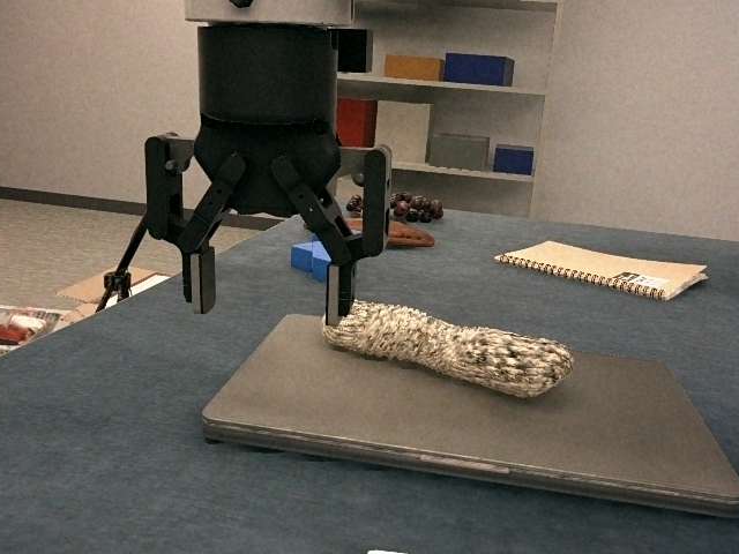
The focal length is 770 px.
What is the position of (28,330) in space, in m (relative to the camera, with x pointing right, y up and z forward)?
(-0.889, -0.140, 2.002)

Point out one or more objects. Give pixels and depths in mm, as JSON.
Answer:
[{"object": "tan spiral notebook", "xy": [641, 271], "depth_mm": 931}, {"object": "brown cloth", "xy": [417, 237], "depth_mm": 1033}, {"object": "grey laptop", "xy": [664, 441], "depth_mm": 460}, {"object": "tripod", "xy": [111, 282], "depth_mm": 1474}]

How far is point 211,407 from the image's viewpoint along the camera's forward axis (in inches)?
17.85

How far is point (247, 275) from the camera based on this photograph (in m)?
0.815

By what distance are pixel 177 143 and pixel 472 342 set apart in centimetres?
23.0

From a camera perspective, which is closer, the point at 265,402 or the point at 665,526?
the point at 665,526

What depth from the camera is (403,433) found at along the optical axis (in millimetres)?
442

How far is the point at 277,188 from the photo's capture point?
0.427 m

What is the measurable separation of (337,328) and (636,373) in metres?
0.222

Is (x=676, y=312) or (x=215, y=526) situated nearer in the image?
(x=215, y=526)

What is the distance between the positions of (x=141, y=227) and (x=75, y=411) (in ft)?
3.236

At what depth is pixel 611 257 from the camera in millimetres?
1008

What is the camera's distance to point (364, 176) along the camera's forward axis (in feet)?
1.367

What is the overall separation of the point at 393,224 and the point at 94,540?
0.773 metres

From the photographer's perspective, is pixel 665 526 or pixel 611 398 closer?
pixel 665 526

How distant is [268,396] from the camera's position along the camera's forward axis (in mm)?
476

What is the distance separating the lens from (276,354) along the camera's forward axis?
548mm

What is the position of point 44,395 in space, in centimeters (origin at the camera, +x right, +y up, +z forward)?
(-20.6, -7.5, 48.8)
